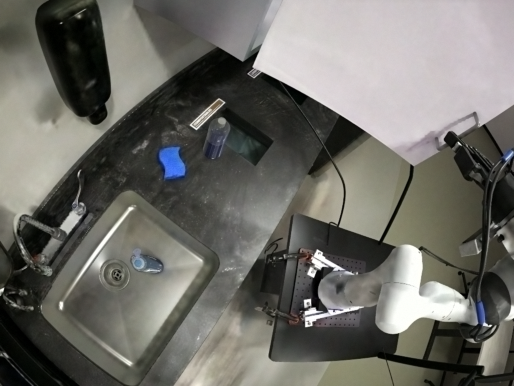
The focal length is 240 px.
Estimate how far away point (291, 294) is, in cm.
86.9
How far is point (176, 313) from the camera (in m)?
0.74
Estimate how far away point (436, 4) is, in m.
0.18
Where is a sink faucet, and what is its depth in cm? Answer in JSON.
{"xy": [29, 261], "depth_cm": 31.7}
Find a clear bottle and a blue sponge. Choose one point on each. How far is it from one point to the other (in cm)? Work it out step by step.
Clear bottle: pixel (219, 137), depth ≈ 70.2 cm
Blue sponge: pixel (177, 170), depth ≈ 75.1 cm
Difference across the image ≈ 16.7 cm
Depth difference = 75.1 - 70.2 = 4.9 cm
Total distance = √(difference across the image² + depth difference²) = √(16.7² + 4.9²) = 17.4 cm
